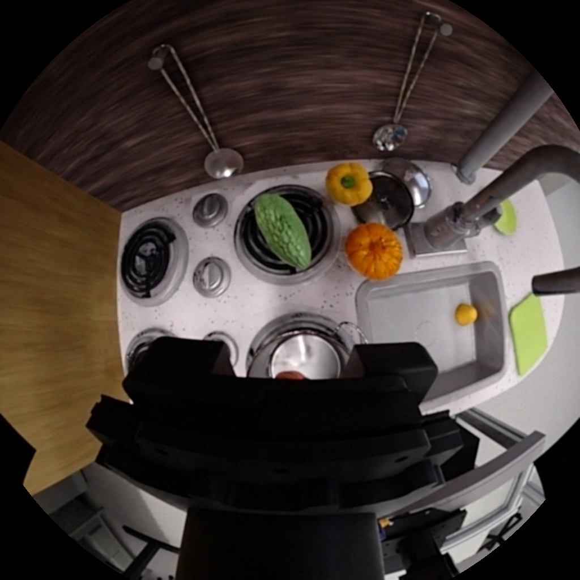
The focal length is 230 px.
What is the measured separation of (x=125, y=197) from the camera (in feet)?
0.865

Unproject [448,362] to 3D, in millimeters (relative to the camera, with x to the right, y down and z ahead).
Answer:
(260, 119, 297)

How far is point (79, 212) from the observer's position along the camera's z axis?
8.12 inches

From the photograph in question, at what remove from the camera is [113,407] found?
35 mm

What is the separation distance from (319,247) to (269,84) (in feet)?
0.591

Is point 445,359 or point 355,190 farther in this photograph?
point 445,359

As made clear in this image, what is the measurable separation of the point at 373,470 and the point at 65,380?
1.046 ft

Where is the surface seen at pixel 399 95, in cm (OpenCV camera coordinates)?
(11.2, -20.0, 15.5)

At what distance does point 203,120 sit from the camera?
176 millimetres

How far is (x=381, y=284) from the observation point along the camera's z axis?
25.3 centimetres

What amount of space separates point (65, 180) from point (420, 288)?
1.724 ft

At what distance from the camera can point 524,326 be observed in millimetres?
220

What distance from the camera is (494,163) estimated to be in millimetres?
241

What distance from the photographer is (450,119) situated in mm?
174

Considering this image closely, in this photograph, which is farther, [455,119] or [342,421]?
[455,119]

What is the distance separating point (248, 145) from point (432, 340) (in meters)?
0.379

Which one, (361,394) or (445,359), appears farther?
(445,359)

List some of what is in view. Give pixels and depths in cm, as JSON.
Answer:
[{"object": "green cutting board", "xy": [524, 312], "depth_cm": 22.2}, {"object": "tap spout", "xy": [492, 192], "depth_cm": 12.5}, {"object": "kitchen utensil", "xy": [384, 141], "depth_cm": 22.4}, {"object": "yellow bell pepper", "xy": [351, 191], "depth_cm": 20.7}, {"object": "lid", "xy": [418, 179], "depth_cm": 25.4}, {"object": "orange pumpkin", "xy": [384, 256], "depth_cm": 21.1}]
